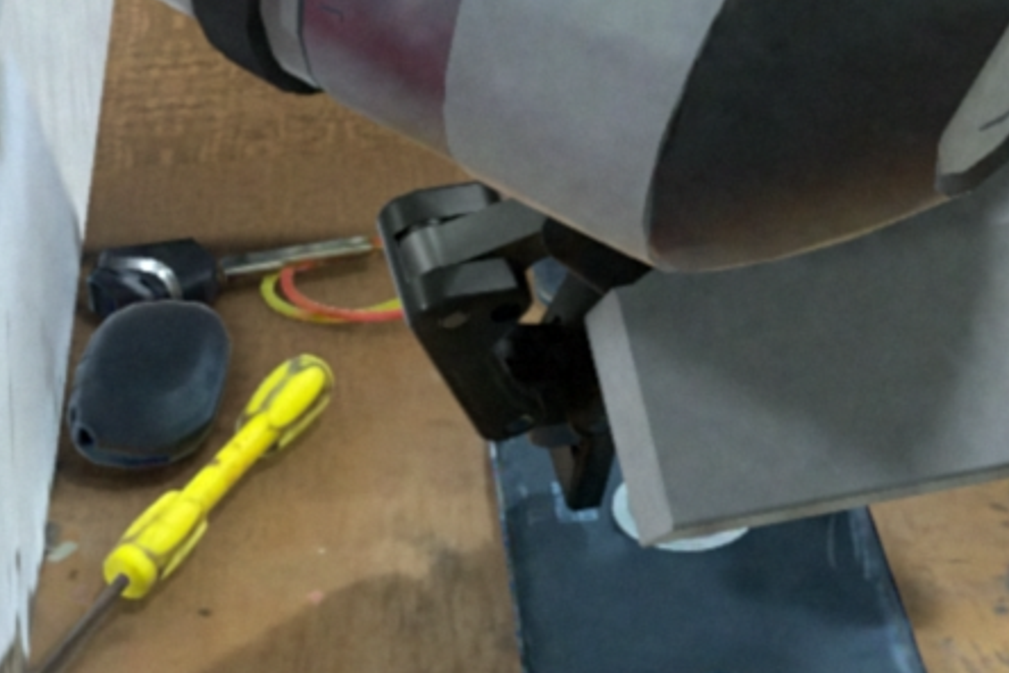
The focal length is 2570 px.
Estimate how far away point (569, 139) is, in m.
0.270
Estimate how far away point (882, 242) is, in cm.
37.5
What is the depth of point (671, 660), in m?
0.524
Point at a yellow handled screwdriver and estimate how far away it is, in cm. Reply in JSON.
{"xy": [178, 514], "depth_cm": 56.5}
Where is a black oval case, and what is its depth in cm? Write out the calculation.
Position in the image: (146, 367)
Edge pixels: (75, 374), (224, 393)
Apparent size = √((224 - 75)² + (393 - 374)²) = 150 px
Real size ≈ 3.6 cm
Distance = focal length · real size / apparent size = 2570 · 3.6 / 150 = 61.7 cm
